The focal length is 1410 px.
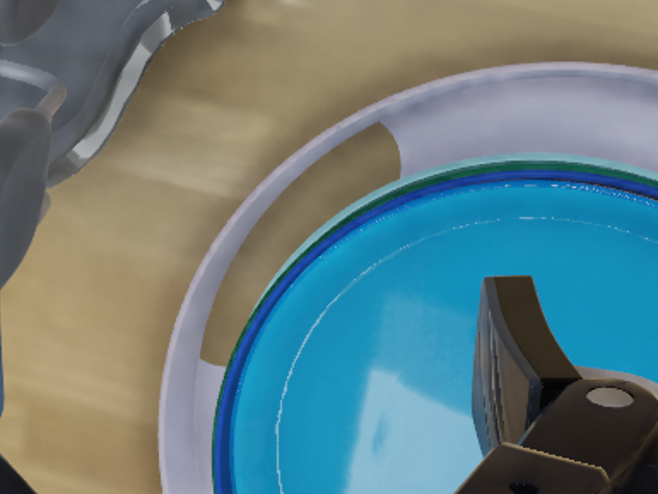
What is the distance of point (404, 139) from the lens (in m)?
0.409

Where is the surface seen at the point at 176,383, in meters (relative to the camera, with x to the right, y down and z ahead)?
(-0.047, 0.042, 0.436)

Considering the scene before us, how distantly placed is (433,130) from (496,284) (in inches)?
8.38

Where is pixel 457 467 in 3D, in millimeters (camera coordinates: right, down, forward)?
(36, 62, 398)

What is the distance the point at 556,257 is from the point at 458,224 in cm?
2.7

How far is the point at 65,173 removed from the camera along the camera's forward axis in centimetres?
39.3

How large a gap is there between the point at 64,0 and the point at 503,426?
0.249 m

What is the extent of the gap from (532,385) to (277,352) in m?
0.233

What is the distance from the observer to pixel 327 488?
16.16 inches

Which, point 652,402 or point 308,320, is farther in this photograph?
point 308,320

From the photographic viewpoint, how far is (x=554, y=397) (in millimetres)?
168

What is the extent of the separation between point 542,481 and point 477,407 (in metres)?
0.064

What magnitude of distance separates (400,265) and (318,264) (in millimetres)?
22

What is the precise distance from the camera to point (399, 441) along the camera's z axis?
400mm

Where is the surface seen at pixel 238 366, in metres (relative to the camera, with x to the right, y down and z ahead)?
(-0.025, 0.033, 0.392)

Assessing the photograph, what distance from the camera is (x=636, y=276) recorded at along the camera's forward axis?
1.208 ft

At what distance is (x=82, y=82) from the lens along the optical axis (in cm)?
39.8

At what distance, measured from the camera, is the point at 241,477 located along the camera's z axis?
409 mm

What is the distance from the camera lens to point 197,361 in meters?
0.443

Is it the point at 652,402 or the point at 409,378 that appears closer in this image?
the point at 652,402
